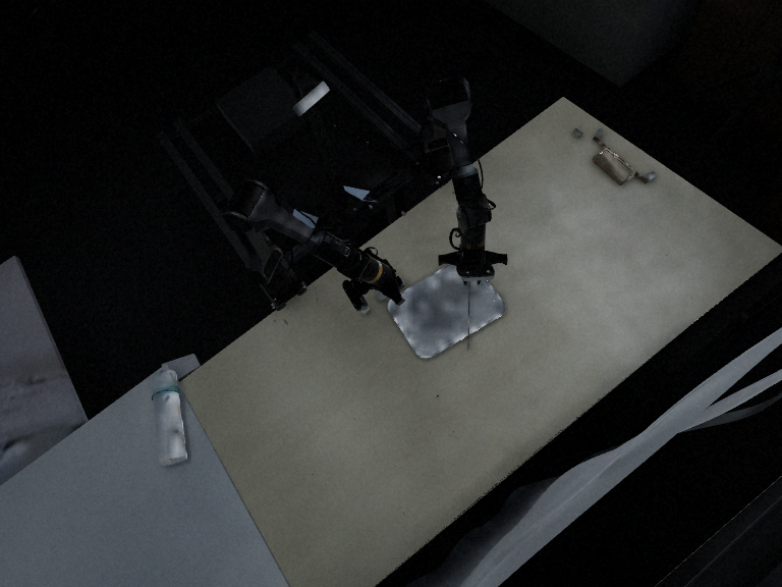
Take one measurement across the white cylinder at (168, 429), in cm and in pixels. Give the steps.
Physical size ≈ 24.2 cm
Opposite edges: (162, 370), (173, 464)
Size in the image = √((173 − 162)² + (464 − 370)²) = 95 px
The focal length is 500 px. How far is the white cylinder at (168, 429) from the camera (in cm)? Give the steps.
Depth = focal length × physical size ÷ size in the image = 500 × 24.2 ÷ 95 = 127.4 cm
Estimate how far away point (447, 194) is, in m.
1.45
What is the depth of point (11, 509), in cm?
132.2
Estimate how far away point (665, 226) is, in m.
1.28
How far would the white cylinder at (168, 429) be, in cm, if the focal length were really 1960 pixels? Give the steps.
Depth = focal length × physical size ÷ size in the image = 1960 × 24.2 ÷ 95 = 499.3 cm
